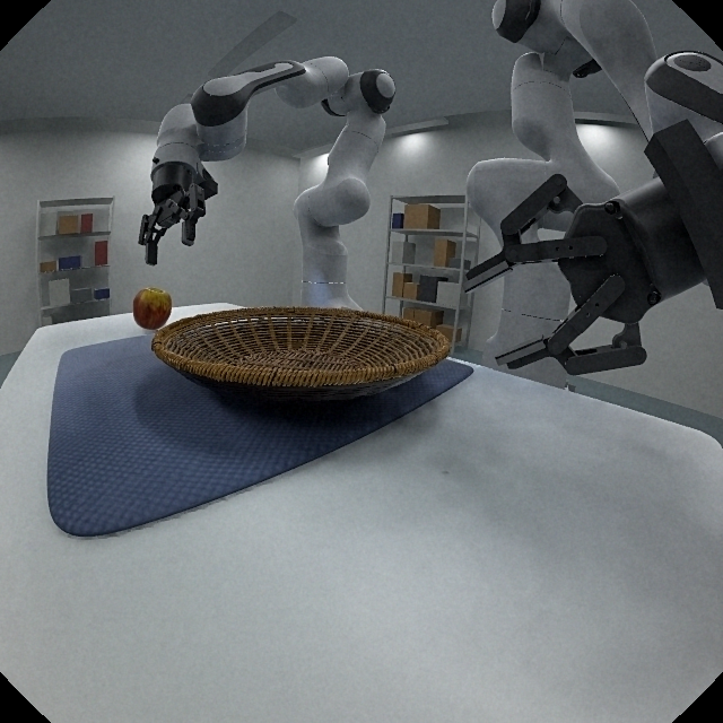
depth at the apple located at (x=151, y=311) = 48.3cm
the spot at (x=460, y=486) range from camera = 17.8cm
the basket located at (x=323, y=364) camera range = 36.4cm
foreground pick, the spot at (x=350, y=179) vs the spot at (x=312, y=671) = The spot at (x=312, y=671)
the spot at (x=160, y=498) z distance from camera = 13.5cm
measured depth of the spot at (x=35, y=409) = 19.6cm
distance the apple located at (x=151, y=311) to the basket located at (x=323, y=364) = 35.2cm
